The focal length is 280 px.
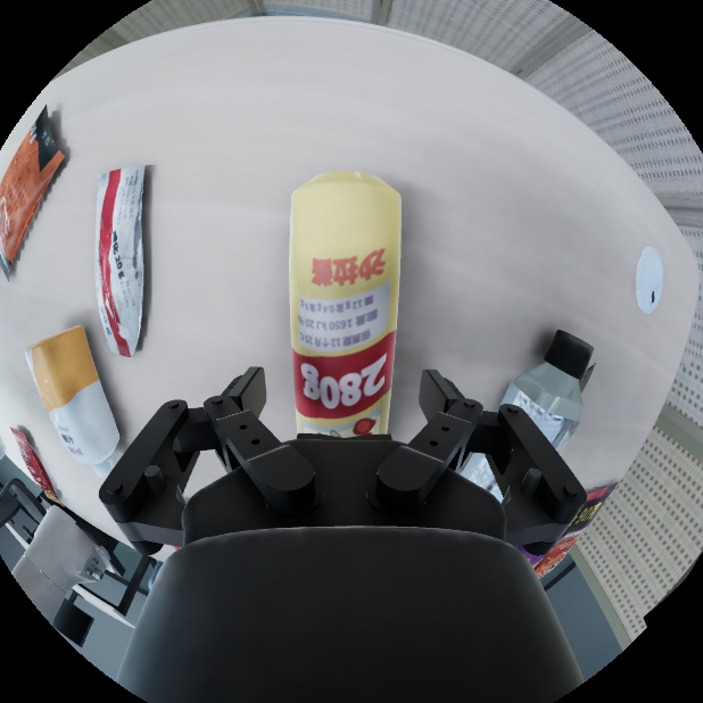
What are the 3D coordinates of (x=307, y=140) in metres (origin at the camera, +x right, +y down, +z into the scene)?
(-0.028, -0.134, 0.140)

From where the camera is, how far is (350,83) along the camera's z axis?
12.5 centimetres

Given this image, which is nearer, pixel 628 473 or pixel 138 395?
pixel 138 395

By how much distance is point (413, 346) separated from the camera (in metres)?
0.187

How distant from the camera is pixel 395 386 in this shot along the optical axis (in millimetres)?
196

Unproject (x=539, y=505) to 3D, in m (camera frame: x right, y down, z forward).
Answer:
(0.055, 0.045, 0.059)

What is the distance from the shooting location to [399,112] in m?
0.134

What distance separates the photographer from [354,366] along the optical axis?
0.129m

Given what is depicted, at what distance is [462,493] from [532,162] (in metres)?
0.222

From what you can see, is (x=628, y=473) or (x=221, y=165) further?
(x=628, y=473)

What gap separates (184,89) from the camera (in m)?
0.115

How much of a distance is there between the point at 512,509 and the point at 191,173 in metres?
0.241

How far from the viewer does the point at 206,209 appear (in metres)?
0.151

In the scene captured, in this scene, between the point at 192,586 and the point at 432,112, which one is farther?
the point at 432,112

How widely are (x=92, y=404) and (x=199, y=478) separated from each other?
0.125 m

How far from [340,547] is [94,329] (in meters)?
0.274

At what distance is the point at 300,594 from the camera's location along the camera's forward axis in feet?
0.061
